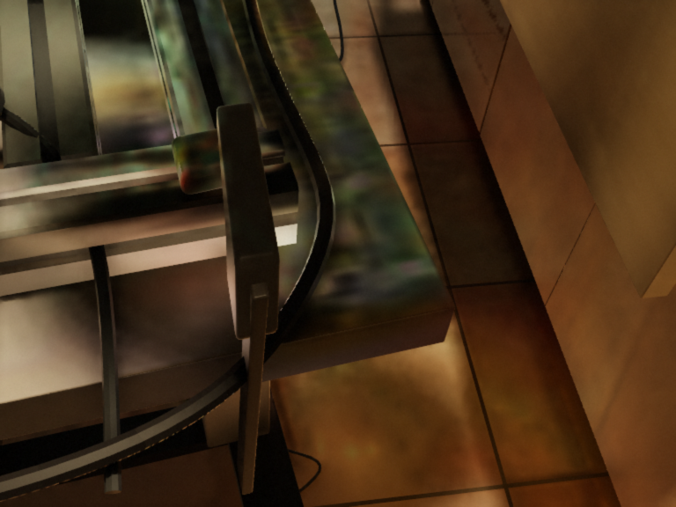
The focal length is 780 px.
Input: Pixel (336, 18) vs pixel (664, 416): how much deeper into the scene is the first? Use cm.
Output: About 89.5 centimetres.
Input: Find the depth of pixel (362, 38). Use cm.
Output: About 175.5 centimetres.
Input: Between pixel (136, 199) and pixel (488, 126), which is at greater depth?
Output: Pixel (488, 126).
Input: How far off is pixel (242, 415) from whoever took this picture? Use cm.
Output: About 35.3 centimetres.
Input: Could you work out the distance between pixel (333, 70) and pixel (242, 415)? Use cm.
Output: About 21.3 centimetres.
